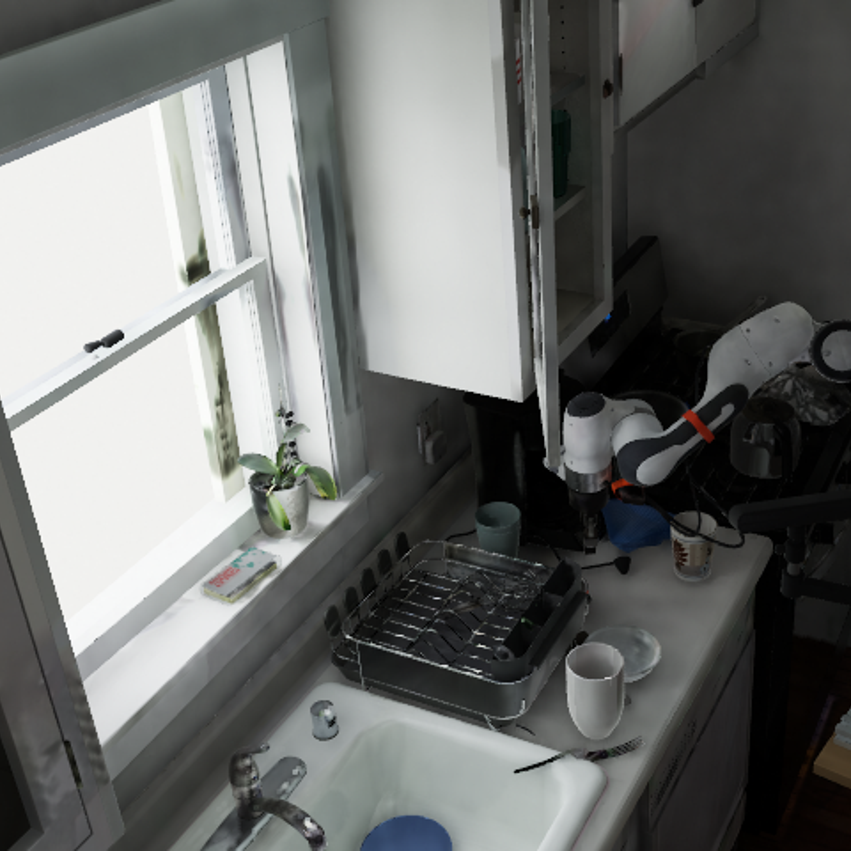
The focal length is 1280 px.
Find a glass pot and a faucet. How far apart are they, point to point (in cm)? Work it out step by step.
Glass pot: pixel (779, 426), depth ≈ 262.2 cm
Faucet: pixel (245, 775), depth ≈ 192.8 cm
Offset across the image ≈ 108.7 cm
Depth offset = 262.2 − 192.8 = 69.4 cm
Straight-line distance = √(offset across the image² + depth offset²) = √(108.7² + 69.4²) = 129.0 cm
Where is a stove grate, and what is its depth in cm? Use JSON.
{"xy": [823, 465], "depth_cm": 274.4}
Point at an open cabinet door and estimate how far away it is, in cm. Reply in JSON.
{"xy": [543, 281], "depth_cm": 174.8}
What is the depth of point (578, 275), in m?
2.410
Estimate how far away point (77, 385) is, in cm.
175.4
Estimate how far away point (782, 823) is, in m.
3.105
